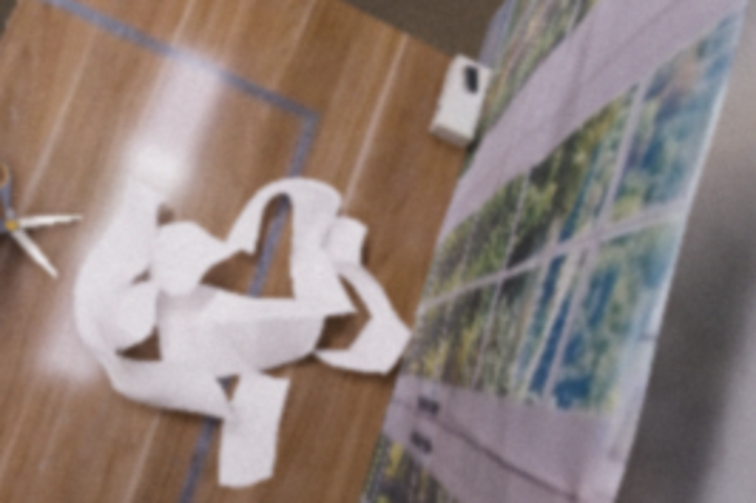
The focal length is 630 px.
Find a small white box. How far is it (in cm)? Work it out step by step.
Pixel: (473, 78)
Endpoints: (449, 141), (473, 62)
Span in pixels = √((473 - 449)² + (141 - 62)²) = 83 px
Physical span ≈ 14.5 cm
Depth = focal length × physical span / span in pixels = 630 × 14.5 / 83 = 110.1 cm
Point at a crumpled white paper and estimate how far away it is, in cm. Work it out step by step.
Pixel: (262, 328)
Endpoints: (125, 396), (340, 196)
Span in pixels = √((340 - 125)² + (396 - 196)²) = 294 px
Physical span ≈ 46.8 cm
Depth = focal length × physical span / span in pixels = 630 × 46.8 / 294 = 100.3 cm
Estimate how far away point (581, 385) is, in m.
0.373
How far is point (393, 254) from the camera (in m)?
1.113
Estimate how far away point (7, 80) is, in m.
0.940
